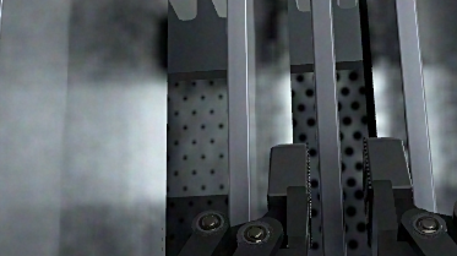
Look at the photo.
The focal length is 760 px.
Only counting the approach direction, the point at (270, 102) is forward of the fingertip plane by 7.3 centimetres.
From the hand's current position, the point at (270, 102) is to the left.
